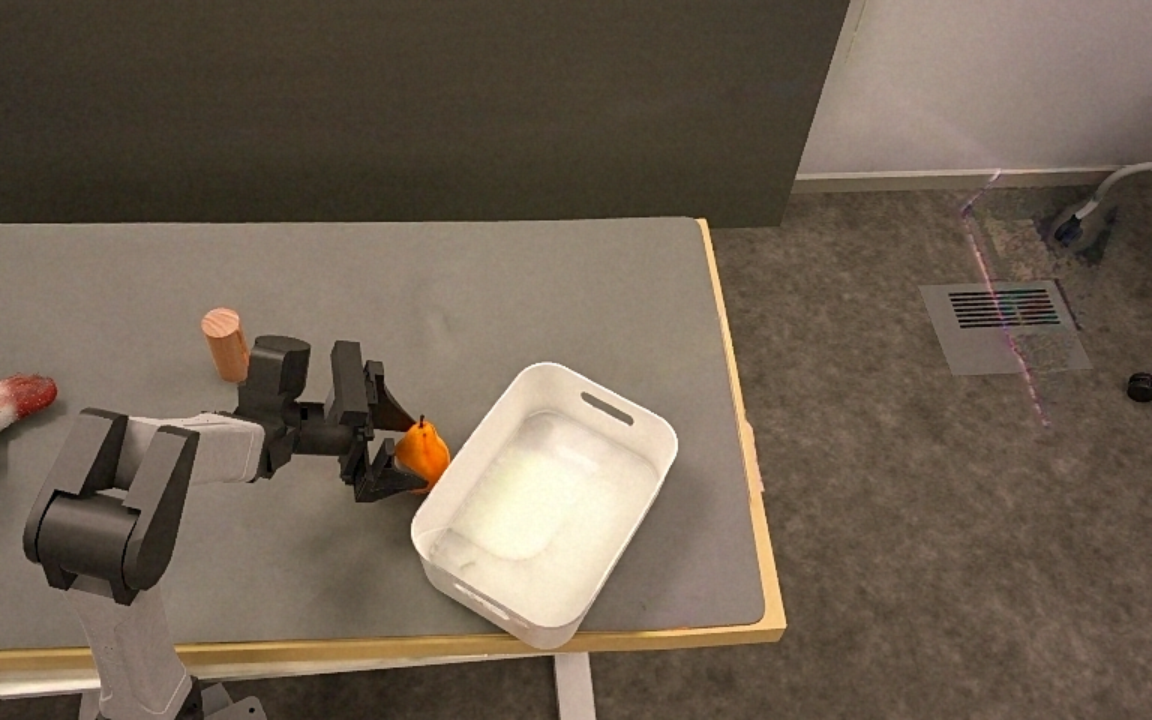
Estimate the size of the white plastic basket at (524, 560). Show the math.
Real span ~ 30.3 cm
Edges: (472, 610), (606, 388)
Apparent span = sqrt((606 - 472)**2 + (610 - 388)**2) = 259 px
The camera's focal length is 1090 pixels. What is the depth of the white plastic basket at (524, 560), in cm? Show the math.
Distance from the camera = focal length * real span / apparent span = 1090 * 30.3 / 259 = 127.5 cm
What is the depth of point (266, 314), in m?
1.432
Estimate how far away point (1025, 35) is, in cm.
238.2
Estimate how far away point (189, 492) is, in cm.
127.4
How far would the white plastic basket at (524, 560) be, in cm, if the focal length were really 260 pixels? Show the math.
Distance from the camera = focal length * real span / apparent span = 260 * 30.3 / 259 = 30.4 cm
